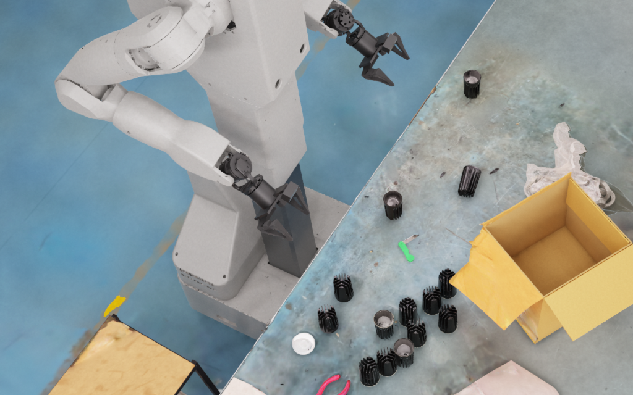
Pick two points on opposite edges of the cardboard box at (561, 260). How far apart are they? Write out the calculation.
Physical size ≈ 37.2 cm
Edge pixels: (482, 310), (616, 226)
Size in pixels = sqrt((616 - 482)^2 + (310 - 226)^2) = 158 px
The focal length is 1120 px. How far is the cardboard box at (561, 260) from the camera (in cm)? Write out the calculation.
Depth = focal length * physical size / size in pixels = 1120 * 37.2 / 158 = 263.7 cm
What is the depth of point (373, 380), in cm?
269.5
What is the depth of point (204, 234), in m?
3.493
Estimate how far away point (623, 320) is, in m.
2.745
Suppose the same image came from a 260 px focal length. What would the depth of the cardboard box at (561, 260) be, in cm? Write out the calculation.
Depth = focal length * physical size / size in pixels = 260 * 37.2 / 158 = 61.2 cm
